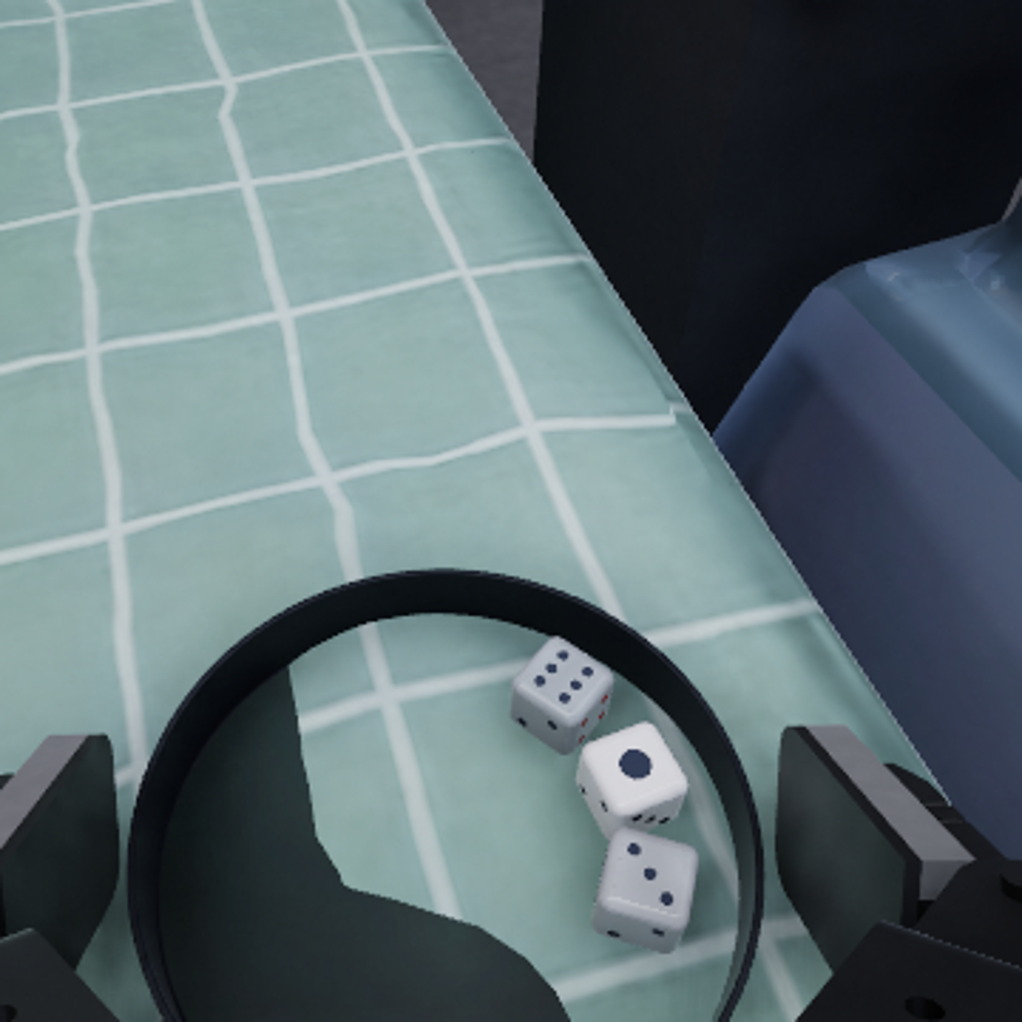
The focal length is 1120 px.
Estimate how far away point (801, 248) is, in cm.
41.6
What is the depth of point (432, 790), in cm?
16.1
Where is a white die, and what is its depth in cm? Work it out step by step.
Pixel: (543, 702)
Edges: (532, 734), (588, 656)
Size in pixels = √((588 - 532)² + (734 - 656)²) = 96 px
Actual size ≈ 1.4 cm
Depth = focal length · actual size / size in pixels = 1120 · 1.4 / 96 = 16.3 cm
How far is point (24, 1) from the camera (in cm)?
32.2
